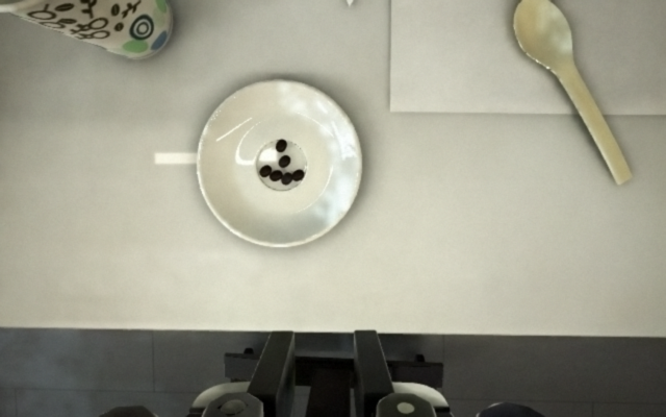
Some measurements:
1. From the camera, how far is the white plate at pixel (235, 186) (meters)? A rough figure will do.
Looks like 0.28 m.
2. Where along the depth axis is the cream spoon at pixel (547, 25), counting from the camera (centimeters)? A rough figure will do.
27 cm, roughly.
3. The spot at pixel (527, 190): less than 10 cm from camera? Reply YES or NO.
NO
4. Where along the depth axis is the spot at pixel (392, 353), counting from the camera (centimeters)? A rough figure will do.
Around 116 cm.
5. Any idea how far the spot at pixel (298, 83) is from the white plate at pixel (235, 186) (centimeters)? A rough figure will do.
Approximately 9 cm.
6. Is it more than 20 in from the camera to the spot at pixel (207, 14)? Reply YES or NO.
NO
